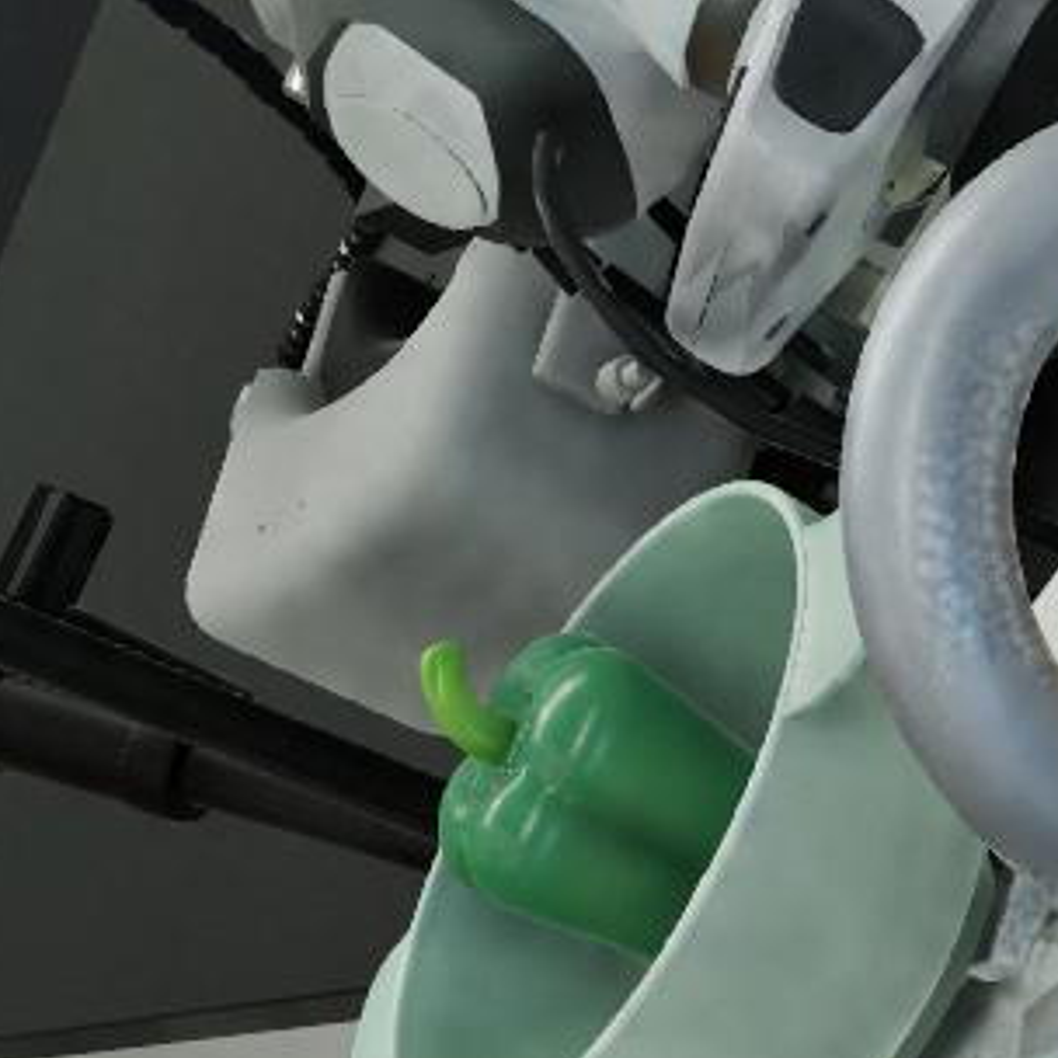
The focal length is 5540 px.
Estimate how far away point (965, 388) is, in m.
0.624
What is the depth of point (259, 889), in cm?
174.1
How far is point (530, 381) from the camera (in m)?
1.315
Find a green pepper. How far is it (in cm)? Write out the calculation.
Location: (582, 837)
Opposite edges: (494, 904), (620, 651)
Apparent size = sqrt((620 - 494)^2 + (904 - 651)^2) = 283 px
True size ≈ 4.5 cm
Distance from the camera = focal length * true size / apparent size = 5540 * 4.5 / 283 = 88.1 cm
